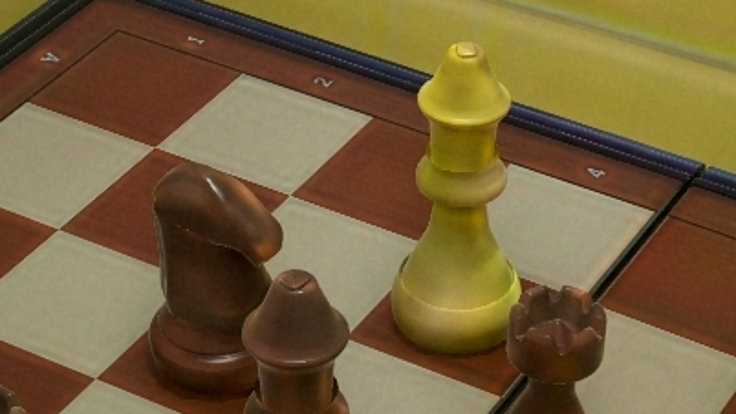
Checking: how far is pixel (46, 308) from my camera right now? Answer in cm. 46.0
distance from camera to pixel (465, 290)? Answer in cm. 44.4
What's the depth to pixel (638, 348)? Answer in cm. 45.2
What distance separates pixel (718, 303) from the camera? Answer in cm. 46.4
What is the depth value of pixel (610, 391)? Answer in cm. 44.2
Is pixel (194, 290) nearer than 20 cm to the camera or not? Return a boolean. False
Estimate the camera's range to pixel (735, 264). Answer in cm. 47.5
